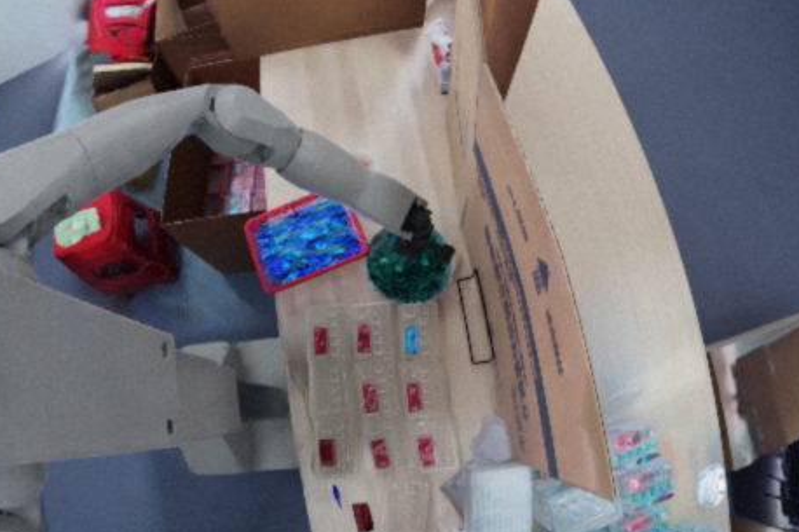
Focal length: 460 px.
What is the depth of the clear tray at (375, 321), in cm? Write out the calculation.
Real size: about 15.4 cm
Opposite edges: (369, 301), (374, 359)
Apparent size = sqrt((374 - 369)^2 + (359 - 301)^2) = 58 px
Depth = focal length * real size / apparent size = 460 * 15.4 / 58 = 122.1 cm
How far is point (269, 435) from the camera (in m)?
1.63
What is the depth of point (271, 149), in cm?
75.8
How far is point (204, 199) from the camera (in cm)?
182.3
